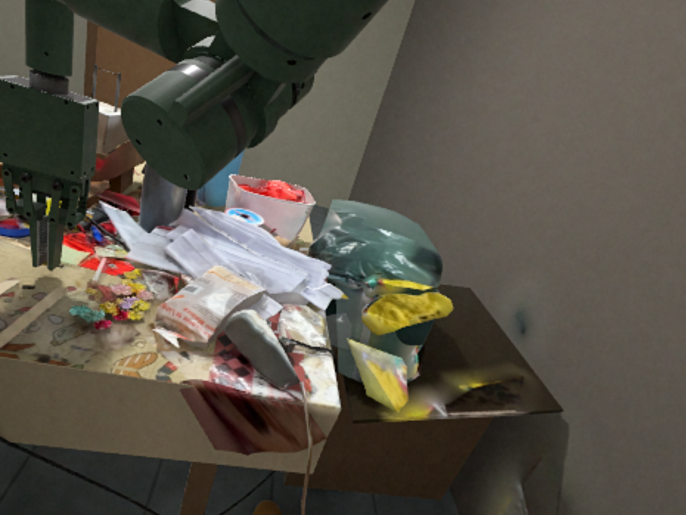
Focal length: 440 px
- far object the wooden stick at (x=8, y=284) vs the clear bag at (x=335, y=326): the clear bag
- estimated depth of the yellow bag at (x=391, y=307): 82.0 cm
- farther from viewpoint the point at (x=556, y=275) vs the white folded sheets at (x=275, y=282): the point at (x=556, y=275)
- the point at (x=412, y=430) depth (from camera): 126.7 cm
